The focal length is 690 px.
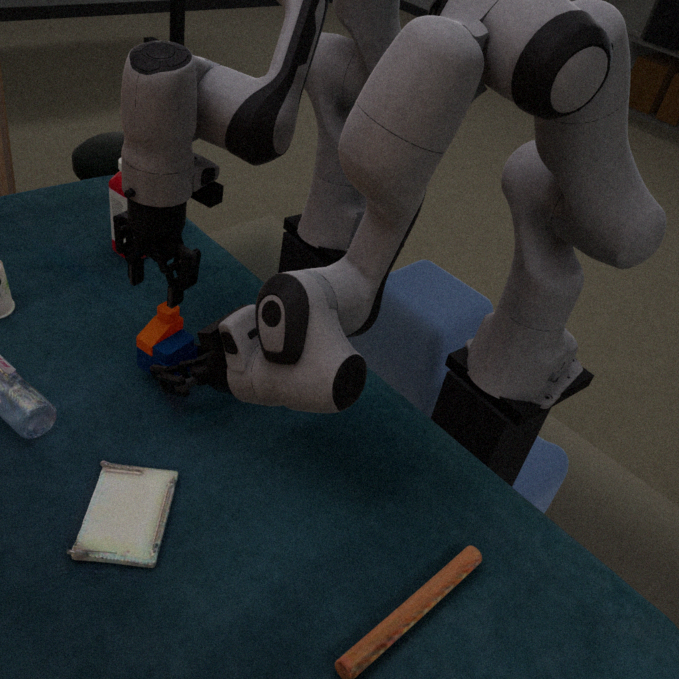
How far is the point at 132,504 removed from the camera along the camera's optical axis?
34.65 inches

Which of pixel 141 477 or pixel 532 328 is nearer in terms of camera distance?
pixel 141 477

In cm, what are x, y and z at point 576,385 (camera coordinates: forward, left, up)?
(119.7, -41.0, -7.9)

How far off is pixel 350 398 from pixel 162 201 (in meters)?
0.336

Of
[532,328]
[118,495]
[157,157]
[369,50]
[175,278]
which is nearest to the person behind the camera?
[157,157]

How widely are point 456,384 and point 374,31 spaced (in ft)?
1.989

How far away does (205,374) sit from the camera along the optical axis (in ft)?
3.110

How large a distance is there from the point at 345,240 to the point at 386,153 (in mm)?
697

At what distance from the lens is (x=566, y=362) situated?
1.194 m

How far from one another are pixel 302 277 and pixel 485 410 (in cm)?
47.6

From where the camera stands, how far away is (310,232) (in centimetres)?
141.3

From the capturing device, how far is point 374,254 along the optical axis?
876mm

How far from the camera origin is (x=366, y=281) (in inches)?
35.40

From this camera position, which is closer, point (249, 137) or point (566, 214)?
point (249, 137)

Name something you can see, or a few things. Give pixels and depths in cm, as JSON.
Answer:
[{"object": "orange block", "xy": [152, 335], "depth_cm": 101.4}, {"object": "white flat tray", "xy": [135, 502], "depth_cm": 88.3}, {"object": "clear plastic water bottle", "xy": [31, 404], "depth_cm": 91.6}, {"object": "wooden rolling stick", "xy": [419, 604], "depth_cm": 81.8}, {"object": "blue block", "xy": [175, 346], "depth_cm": 101.4}]

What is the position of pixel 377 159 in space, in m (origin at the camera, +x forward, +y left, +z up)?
(0.711, -0.039, 0.185)

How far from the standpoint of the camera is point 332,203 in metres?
1.365

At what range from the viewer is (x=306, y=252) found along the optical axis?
4.712ft
